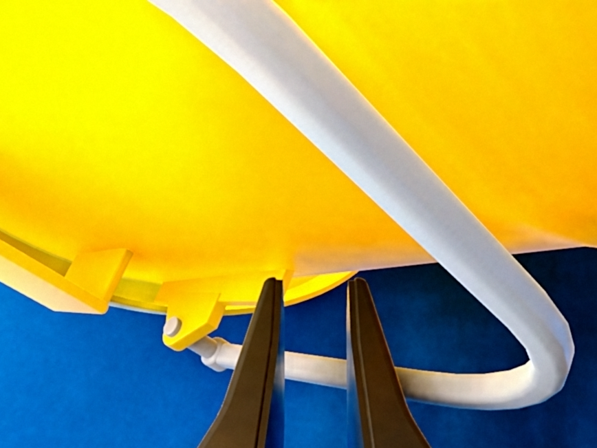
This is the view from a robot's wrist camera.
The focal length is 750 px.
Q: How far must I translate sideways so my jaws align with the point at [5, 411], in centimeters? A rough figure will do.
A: Left 8 cm
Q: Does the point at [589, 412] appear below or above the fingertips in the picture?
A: Below
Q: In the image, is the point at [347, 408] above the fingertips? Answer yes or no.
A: No
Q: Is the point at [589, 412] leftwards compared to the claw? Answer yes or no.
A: No
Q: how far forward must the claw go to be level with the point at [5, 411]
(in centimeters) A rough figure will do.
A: Approximately 3 cm
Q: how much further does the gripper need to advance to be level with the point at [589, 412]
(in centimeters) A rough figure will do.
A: Approximately 4 cm
